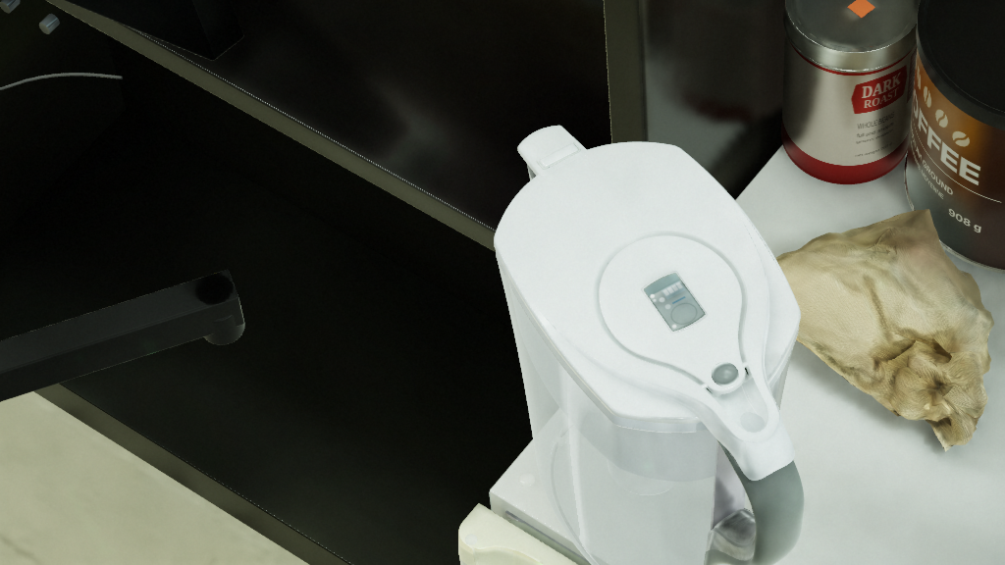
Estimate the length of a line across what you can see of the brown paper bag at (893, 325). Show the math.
Physical size ≈ 16.2 cm
Edges: (847, 230), (951, 446)
Apparent size = √((951 - 847)² + (446 - 230)²) = 240 px
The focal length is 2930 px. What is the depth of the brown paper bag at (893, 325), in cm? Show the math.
Depth = focal length × physical size / apparent size = 2930 × 16.2 / 240 = 197.8 cm
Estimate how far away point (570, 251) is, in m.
1.66
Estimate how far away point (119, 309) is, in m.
1.43
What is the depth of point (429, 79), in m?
2.24
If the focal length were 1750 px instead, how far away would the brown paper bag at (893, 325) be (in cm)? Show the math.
Depth = focal length × physical size / apparent size = 1750 × 16.2 / 240 = 118.1 cm
